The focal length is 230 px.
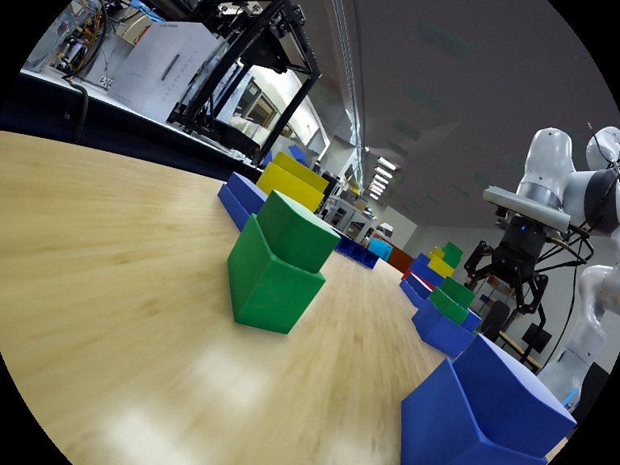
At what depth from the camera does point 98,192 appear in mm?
107

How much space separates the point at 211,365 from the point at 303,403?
3.9 cm

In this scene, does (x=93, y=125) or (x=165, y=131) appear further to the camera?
(x=165, y=131)

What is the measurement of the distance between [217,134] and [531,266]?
0.780m

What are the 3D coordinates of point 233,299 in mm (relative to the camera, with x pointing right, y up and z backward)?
(-39, -34, -110)

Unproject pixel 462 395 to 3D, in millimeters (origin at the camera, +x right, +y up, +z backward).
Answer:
(61, -65, -61)

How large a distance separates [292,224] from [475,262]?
380 mm

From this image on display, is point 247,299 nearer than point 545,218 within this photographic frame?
Yes

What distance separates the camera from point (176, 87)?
0.334 m

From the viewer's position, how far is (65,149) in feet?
0.359

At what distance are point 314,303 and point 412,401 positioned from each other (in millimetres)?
101

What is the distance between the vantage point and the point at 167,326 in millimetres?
71

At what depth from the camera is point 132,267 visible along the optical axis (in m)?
0.083

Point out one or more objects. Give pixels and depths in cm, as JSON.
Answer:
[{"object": "white box", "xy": [161, 47], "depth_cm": 28.3}, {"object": "green toy brick", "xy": [279, 288], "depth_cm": 9.9}, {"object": "blue toy brick", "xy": [436, 333], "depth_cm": 21.5}]

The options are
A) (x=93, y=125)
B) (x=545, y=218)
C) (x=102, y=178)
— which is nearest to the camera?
(x=102, y=178)

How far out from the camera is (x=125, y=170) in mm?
166

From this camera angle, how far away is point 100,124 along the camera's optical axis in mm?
228

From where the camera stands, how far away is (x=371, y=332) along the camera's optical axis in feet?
0.575
